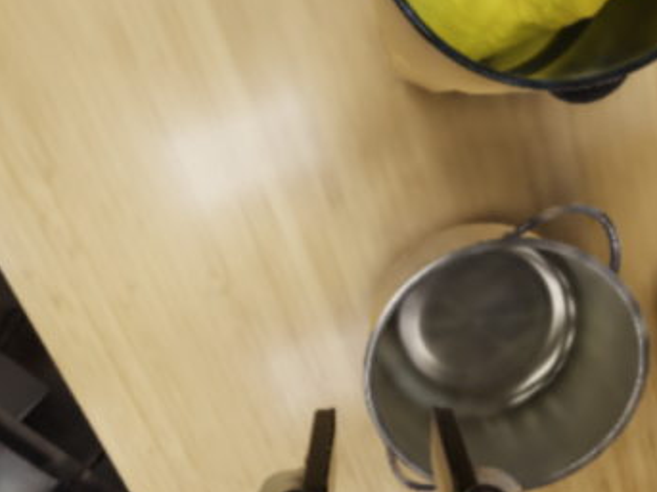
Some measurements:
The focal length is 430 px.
- lens-to-pot at (564, 335) distance: 22.6cm
- the spot at (566, 148) depth estimate: 20.5cm
- measured depth of the spot at (238, 240): 22.8cm
- the spot at (654, 433) depth from viewpoint: 24.3cm
- the spot at (257, 165) distance to camera: 21.7cm
- estimated 3D distance, the spot at (136, 156) to the pot at (564, 335): 24.1cm
